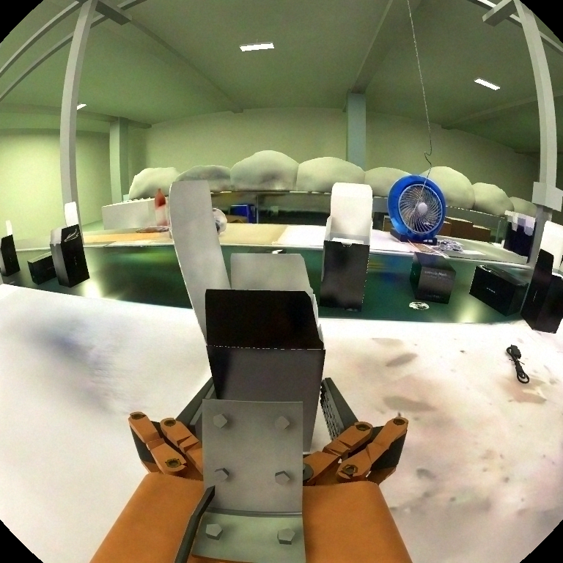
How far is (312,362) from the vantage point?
0.458 ft

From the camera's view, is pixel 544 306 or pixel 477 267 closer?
pixel 544 306

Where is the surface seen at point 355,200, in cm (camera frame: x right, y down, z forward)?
(12.7, -13.8, 40.5)

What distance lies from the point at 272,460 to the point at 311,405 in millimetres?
108

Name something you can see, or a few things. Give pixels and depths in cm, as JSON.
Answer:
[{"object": "blue desk fan", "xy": [399, 205], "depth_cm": 85.2}, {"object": "closed black box", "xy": [435, 282], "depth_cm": 42.2}]

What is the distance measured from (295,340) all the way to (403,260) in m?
0.660

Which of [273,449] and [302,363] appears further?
[302,363]

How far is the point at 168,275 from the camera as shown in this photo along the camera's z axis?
1.842 ft

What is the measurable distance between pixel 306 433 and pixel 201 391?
8.6 cm

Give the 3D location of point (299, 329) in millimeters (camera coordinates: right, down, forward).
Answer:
(10, 26, 134)

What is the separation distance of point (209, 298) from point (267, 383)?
0.063 metres

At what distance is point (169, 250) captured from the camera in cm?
76.9

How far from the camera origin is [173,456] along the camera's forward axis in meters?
0.077

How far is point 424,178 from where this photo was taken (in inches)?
32.25

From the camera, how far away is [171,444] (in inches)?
3.77

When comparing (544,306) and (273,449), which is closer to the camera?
(273,449)

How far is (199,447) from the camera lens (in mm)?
87

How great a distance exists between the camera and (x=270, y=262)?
0.634 ft
